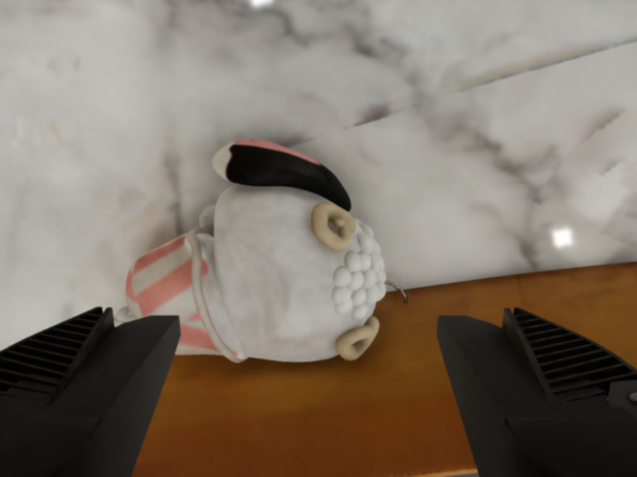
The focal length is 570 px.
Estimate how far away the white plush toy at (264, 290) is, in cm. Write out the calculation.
Actual span: about 9.1 cm
Edge pixels: (216, 355), (342, 186)
Span in the image = sqrt((342 - 216)^2 + (355 - 186)^2) = 211 px
Depth = focal length * actual span / span in the image = 570 * 9.1 / 211 = 24.6 cm
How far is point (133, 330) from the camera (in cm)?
16.8
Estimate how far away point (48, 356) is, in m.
0.144
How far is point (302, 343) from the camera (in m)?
0.245
